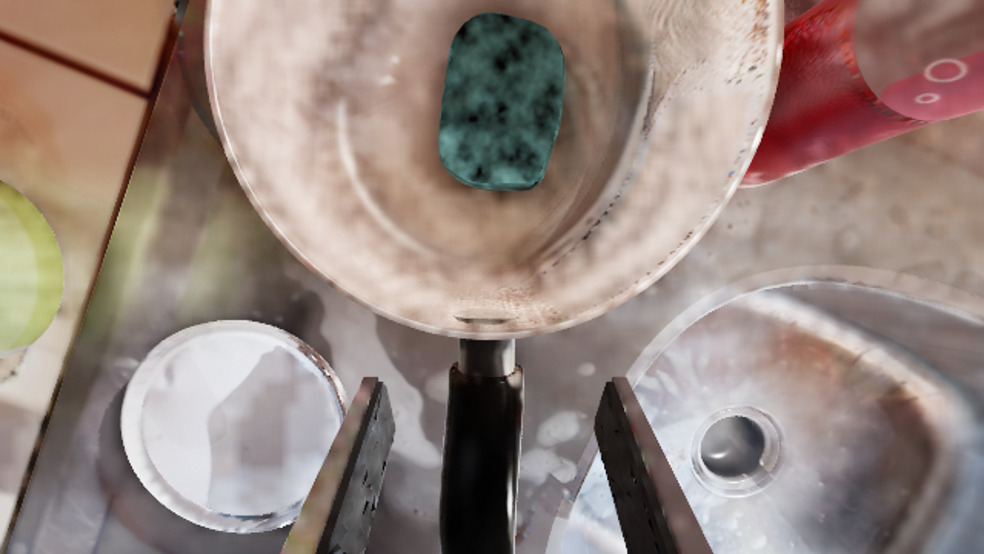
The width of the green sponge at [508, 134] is 0.05 m.
